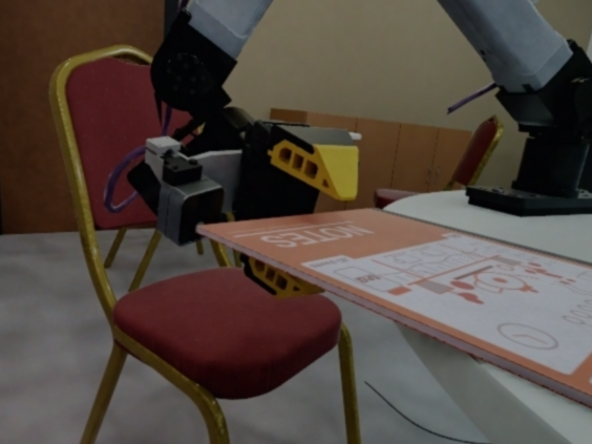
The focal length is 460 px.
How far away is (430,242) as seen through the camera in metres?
0.292

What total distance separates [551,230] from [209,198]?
299 mm

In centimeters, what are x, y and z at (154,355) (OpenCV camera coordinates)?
(-24.3, 22.9, 77.5)

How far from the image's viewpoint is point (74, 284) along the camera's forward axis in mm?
1945

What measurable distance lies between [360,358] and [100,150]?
1.112m

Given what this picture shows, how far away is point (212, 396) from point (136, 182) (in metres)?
0.441

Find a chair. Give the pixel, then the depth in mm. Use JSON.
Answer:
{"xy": [151, 247], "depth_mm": 1918}

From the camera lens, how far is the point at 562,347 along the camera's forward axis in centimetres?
15.9

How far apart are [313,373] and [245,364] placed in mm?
814

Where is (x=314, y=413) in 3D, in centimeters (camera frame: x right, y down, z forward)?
(5.1, 54.2, 127.7)

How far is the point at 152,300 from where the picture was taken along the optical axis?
90.0 cm

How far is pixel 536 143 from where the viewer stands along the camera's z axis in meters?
0.506

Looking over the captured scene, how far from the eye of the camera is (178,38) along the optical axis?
37.6 centimetres

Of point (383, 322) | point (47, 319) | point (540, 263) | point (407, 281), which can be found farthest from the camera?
point (383, 322)

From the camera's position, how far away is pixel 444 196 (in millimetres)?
548

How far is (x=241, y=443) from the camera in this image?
112.7cm

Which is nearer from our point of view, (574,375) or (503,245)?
(574,375)

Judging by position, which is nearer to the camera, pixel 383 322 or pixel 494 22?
pixel 494 22
